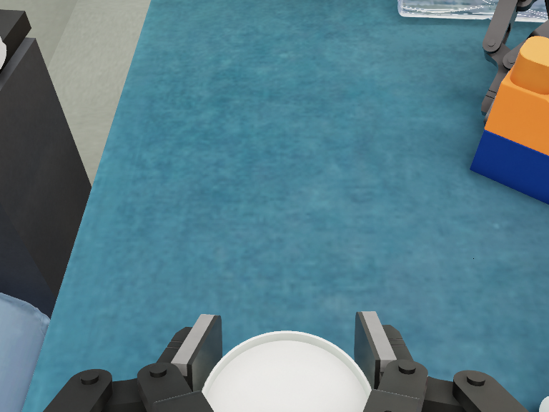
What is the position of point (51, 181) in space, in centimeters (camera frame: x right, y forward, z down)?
(-22.5, 56.8, -2.5)

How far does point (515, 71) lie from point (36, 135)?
0.42m

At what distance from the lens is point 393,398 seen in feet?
0.47

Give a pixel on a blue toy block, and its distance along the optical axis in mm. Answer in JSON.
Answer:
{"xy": [518, 170], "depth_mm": 376}

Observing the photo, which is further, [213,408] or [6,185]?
[6,185]

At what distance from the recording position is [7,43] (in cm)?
49.0

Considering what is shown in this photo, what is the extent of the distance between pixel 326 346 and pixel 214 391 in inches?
1.51

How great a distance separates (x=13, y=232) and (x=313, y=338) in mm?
412

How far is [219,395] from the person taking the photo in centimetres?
17.7

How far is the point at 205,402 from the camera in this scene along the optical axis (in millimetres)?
141

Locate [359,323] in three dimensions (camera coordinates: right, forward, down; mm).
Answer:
(30, 201, 42)

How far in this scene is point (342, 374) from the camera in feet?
0.59

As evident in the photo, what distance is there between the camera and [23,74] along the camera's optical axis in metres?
0.50

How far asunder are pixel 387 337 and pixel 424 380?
0.04 meters

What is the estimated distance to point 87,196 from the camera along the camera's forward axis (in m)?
0.66

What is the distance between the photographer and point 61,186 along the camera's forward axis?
591 millimetres

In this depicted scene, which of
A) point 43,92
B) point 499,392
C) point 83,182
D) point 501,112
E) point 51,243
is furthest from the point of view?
point 83,182

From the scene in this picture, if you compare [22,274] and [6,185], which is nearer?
[6,185]
